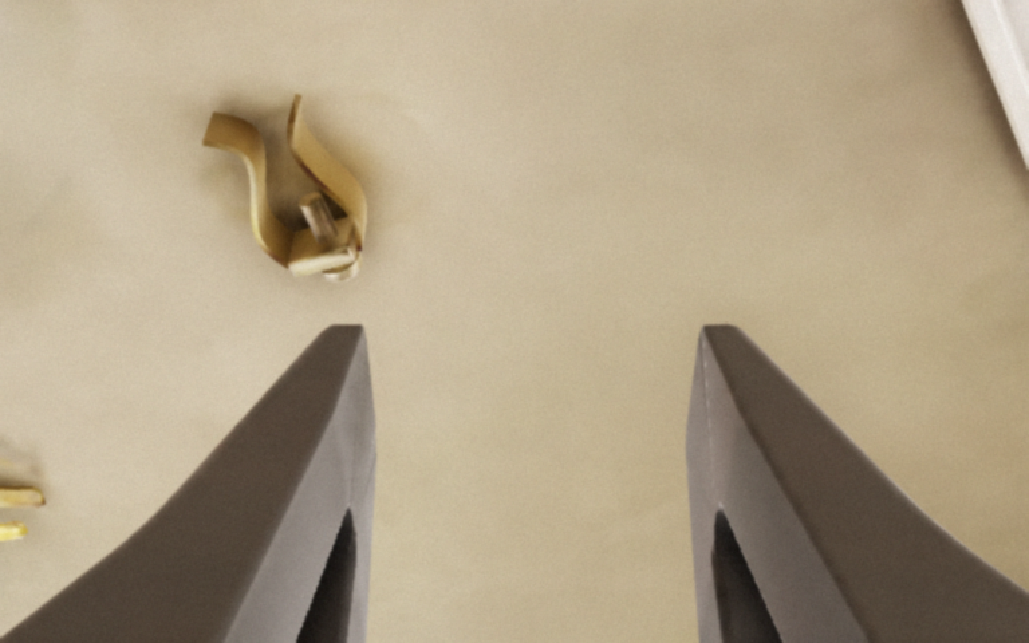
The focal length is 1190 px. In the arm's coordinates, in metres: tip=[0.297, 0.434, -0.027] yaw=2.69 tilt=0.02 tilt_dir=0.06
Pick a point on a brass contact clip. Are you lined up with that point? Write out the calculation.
Brass contact clip: at (308, 249)
Where the gripper would land: (533, 132)
Offset right in the image ~ -0.025 m
Offset up in the image ~ -0.012 m
Image right, in the arm's axes = (cos(yaw), sin(yaw)) = (cos(2.69), sin(2.69)) = (-0.900, 0.436)
Image up, in the arm's axes = (-sin(yaw), cos(yaw)) = (-0.436, -0.900)
Move = offset right * image right + offset up * image up = -0.025 * (-0.900, 0.436) + (-0.012) * (-0.436, -0.900) = (0.028, 0.000) m
Target = tip + move = (0.297, 0.434) + (0.028, 0.000) = (0.325, 0.434) m
Distance to move = sqrt(0.028**2 + 0.000**2) = 0.028 m
Lined up (within 0.02 m)? 0.028 >= 0.02, so no
